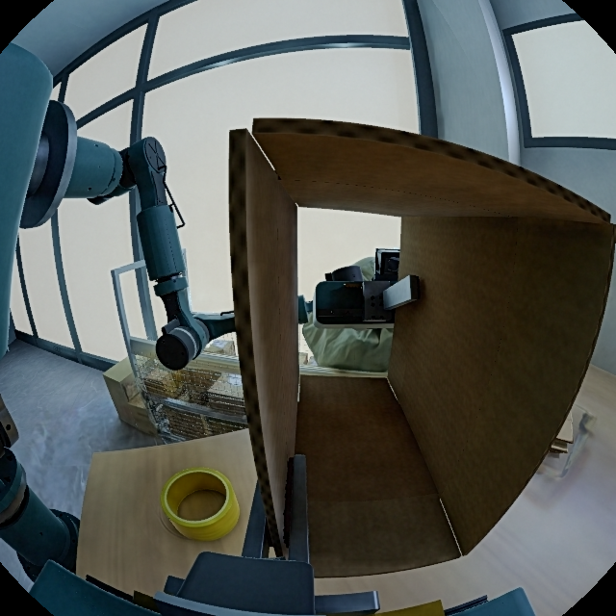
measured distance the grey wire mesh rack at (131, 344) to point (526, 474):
1.236 m.
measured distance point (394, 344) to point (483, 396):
0.146 m.
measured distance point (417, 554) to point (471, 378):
0.097 m.
